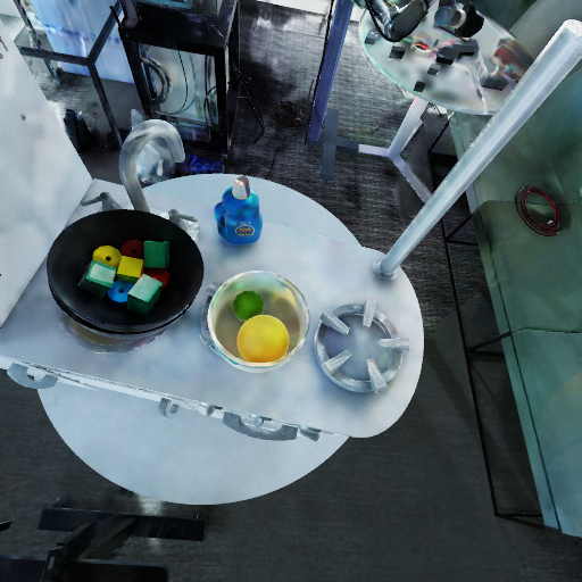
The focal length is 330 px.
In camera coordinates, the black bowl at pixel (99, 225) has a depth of 42.6 centimeters.
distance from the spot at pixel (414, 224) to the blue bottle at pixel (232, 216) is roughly 24.9 centimeters
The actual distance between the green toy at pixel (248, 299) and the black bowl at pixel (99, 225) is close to 21.6 centimeters.
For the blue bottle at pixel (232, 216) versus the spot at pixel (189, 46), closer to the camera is the blue bottle at pixel (232, 216).
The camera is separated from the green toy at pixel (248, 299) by 42.9 centimeters.
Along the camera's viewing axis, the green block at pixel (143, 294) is 40.8 centimeters out.
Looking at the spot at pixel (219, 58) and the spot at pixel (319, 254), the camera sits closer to the spot at pixel (319, 254).
